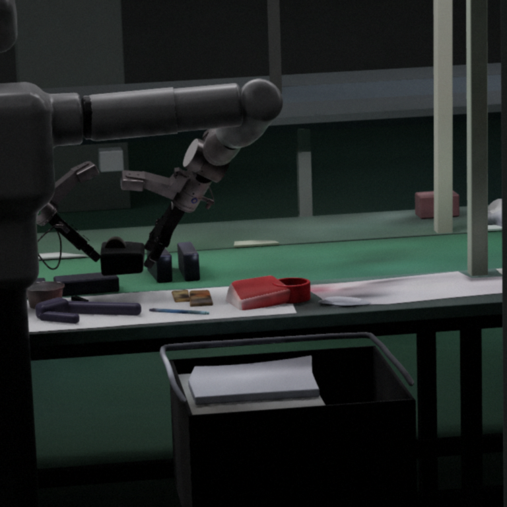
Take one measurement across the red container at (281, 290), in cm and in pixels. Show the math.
True size ≈ 18.1 cm
Edges: (225, 297), (310, 285)
Apparent size = √((310 - 225)² + (297 - 285)²) = 86 px
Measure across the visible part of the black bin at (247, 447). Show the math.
True size ≈ 49.3 cm
Edges: (171, 423), (415, 419)
Apparent size = √((415 - 171)² + (423 - 419)²) = 244 px
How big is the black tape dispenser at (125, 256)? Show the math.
True size ≈ 9.3 cm
Edges: (100, 256), (144, 256)
Apparent size = 144 - 100 = 44 px
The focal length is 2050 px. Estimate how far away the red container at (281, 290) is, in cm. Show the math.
Depth = focal length · true size / apparent size = 2050 · 18.1 / 86 = 431.5 cm
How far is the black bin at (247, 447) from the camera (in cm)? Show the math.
Depth = focal length · true size / apparent size = 2050 · 49.3 / 244 = 414.2 cm
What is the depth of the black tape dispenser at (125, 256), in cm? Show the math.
Depth = focal length · true size / apparent size = 2050 · 9.3 / 44 = 433.3 cm
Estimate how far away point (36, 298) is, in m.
4.311
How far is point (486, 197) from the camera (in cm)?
445.3
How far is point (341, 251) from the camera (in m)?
4.775
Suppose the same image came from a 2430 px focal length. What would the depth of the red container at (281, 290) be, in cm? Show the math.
Depth = focal length · true size / apparent size = 2430 · 18.1 / 86 = 511.4 cm
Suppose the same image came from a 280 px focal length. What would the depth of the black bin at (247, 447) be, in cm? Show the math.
Depth = focal length · true size / apparent size = 280 · 49.3 / 244 = 56.6 cm
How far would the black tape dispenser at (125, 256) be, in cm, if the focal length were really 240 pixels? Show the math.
Depth = focal length · true size / apparent size = 240 · 9.3 / 44 = 50.7 cm
